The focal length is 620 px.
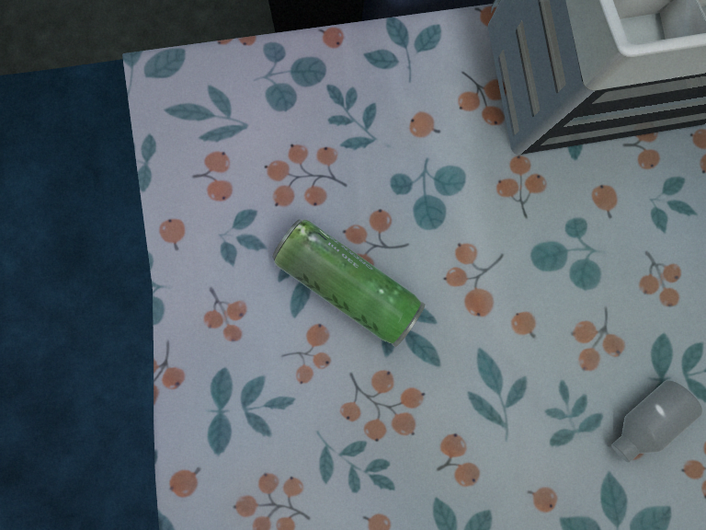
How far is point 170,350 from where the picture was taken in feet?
2.072

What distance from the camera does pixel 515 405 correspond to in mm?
637

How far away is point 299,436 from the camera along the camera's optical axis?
62.9 centimetres

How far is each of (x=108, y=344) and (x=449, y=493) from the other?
0.375 metres

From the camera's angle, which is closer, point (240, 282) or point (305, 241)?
point (305, 241)

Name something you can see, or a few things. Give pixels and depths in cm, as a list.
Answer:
- bottle (642, 426): 60.0 cm
- green drink can (317, 273): 58.9 cm

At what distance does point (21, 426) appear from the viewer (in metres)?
0.622

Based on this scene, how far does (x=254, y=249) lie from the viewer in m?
0.641

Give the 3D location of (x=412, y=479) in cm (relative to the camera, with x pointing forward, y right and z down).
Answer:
(62.9, 6.0, 21.7)

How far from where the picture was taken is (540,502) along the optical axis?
2.069 feet

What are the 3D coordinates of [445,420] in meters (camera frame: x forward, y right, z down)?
(0.634, 0.094, 0.158)

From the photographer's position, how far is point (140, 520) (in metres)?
0.619

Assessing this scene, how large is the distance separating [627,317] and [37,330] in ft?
1.984

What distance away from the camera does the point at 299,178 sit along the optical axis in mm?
648

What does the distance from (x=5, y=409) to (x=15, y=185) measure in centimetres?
22.7

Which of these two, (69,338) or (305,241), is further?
(69,338)

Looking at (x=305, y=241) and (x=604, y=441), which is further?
(x=604, y=441)
